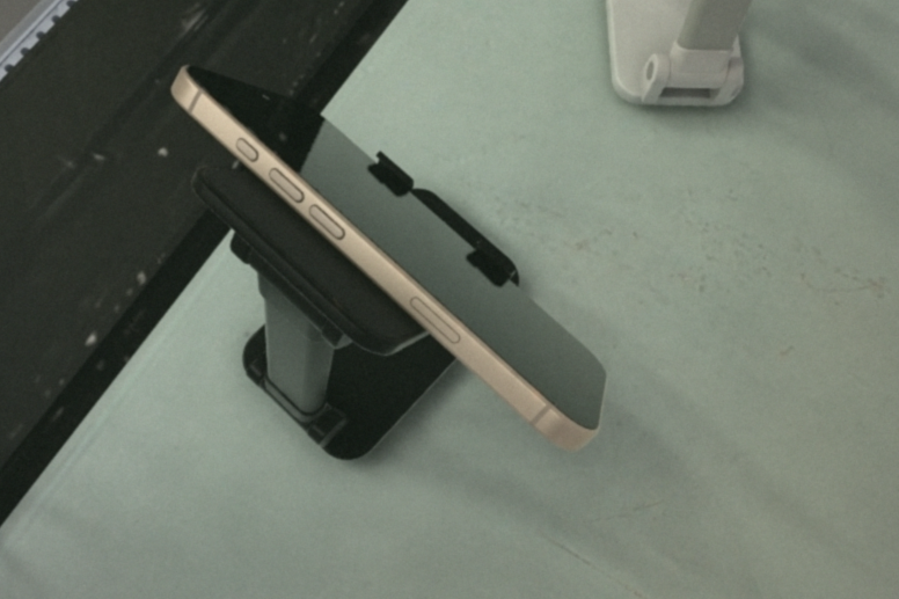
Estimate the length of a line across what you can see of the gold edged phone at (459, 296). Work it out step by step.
True span ≈ 14.5 cm
Opposite edges: (213, 71), (599, 424)
Span in pixels = √((599 - 213)² + (424 - 71)²) = 523 px
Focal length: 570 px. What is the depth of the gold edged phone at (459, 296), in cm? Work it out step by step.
Depth = focal length × true span / span in pixels = 570 × 14.5 / 523 = 15.8 cm
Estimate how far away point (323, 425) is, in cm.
21.6
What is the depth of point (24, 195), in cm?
25.5
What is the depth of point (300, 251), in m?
0.131
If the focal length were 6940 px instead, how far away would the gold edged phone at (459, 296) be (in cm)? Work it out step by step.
Depth = focal length × true span / span in pixels = 6940 × 14.5 / 523 = 192.4 cm
